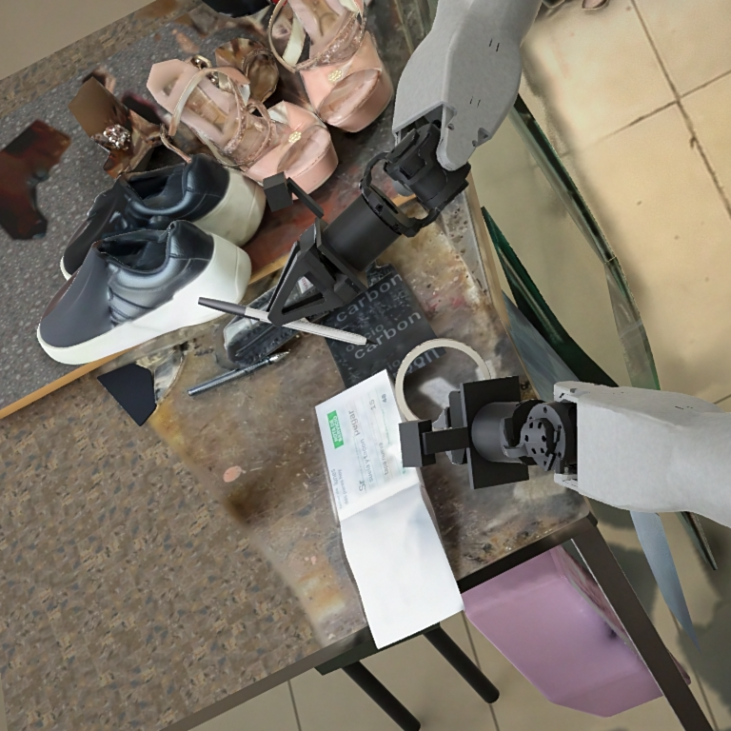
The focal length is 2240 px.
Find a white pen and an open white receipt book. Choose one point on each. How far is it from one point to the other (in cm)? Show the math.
White pen: at (322, 330), depth ~ 224.6 cm
Open white receipt book: at (404, 606), depth ~ 225.8 cm
Offset in the image plane ~ 28.9 cm
Depth offset = 225.8 - 224.6 = 1.2 cm
Straight-line distance = sqrt(offset in the image plane**2 + depth offset**2) = sqrt(28.9**2 + 1.2**2) = 28.9 cm
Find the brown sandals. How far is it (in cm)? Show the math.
Pixel: (132, 145)
Opposite edges: (69, 102), (148, 160)
Span in the image = sqrt((148 - 69)**2 + (160 - 102)**2) = 98 px
Actual span ~ 12.9 cm
Depth = focal length * actual span / span in the image = 2240 * 12.9 / 98 = 294.9 cm
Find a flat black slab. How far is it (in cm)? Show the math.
Pixel: (137, 389)
Opposite edges: (118, 402), (151, 373)
Span in the image = sqrt((151 - 118)**2 + (402 - 373)**2) = 44 px
Actual span ~ 5.2 cm
Depth = focal length * actual span / span in the image = 2240 * 5.2 / 44 = 264.7 cm
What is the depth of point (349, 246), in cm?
219.4
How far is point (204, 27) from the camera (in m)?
2.913
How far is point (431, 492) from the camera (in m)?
2.329
